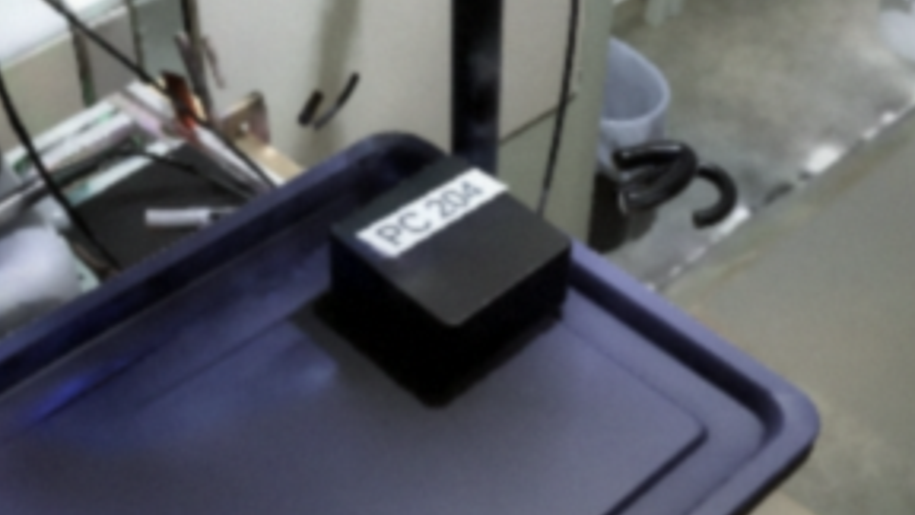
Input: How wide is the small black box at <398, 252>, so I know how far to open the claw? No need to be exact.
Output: I'd estimate 0.13 m.
